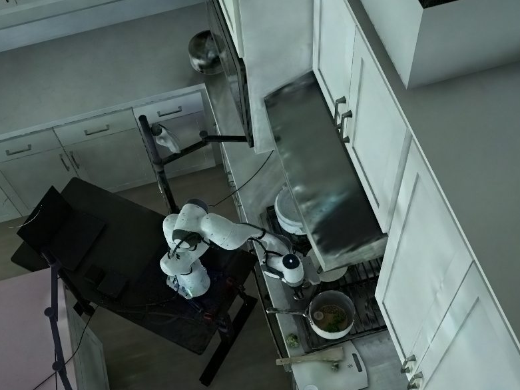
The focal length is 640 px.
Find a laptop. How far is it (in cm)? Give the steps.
Position in the image: (52, 209)
Edge pixels: (32, 211), (89, 250)
Apparent span = sqrt((89 - 32)^2 + (250 - 211)^2) = 69 px
Real span ≈ 35.2 cm
Depth = focal length * real span / apparent span = 640 * 35.2 / 69 = 326.5 cm
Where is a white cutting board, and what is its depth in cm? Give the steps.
Position in the image: (357, 380)
Edge pixels: (296, 384), (363, 362)
Apparent span = sqrt((363 - 296)^2 + (384 - 362)^2) = 71 px
Real span ≈ 31.2 cm
Depth = focal length * real span / apparent span = 640 * 31.2 / 71 = 281.2 cm
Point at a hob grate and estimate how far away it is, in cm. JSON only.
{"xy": [309, 343], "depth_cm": 284.9}
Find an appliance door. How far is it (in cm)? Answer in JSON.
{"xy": [223, 53], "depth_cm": 275.9}
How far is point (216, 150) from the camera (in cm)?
427.8
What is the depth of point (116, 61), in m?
3.798
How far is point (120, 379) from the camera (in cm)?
383.7
